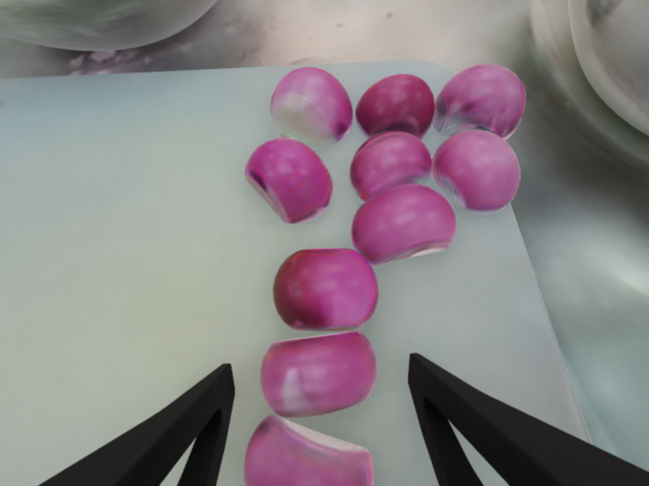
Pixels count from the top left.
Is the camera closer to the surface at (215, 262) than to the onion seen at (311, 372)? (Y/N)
N
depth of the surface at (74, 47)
About 18.8 centimeters.
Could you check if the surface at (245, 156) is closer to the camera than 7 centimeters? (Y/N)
N
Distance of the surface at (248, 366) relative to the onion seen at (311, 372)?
I get 3.9 centimeters.
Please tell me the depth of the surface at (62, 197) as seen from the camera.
15.0 centimeters or so.
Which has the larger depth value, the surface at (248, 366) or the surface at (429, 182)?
The surface at (429, 182) is the farther one.
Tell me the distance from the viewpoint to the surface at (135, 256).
I'd estimate 14.1 centimeters.
